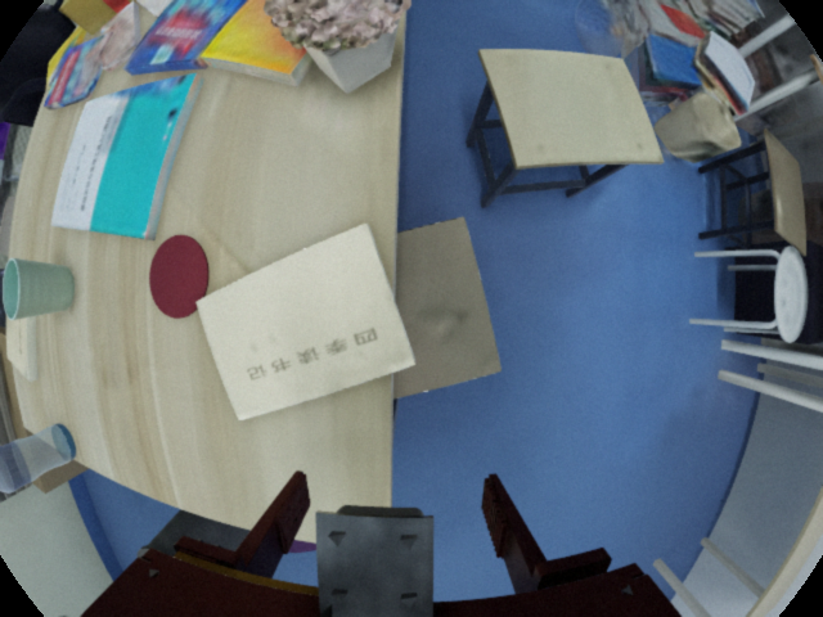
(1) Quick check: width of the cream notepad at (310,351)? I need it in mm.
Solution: 125
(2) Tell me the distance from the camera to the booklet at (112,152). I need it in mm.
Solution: 264
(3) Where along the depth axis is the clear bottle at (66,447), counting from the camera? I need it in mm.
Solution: 280
